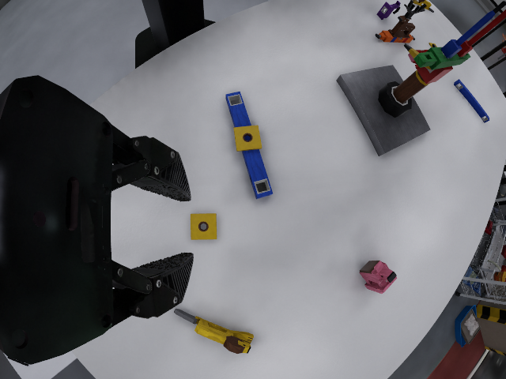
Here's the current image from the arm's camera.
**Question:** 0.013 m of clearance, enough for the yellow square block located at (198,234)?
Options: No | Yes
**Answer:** No

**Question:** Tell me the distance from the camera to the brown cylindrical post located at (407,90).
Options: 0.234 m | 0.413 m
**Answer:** 0.234 m

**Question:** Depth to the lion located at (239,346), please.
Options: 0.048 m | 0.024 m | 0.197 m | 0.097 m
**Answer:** 0.197 m

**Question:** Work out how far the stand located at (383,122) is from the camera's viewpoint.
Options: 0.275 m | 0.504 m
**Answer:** 0.275 m

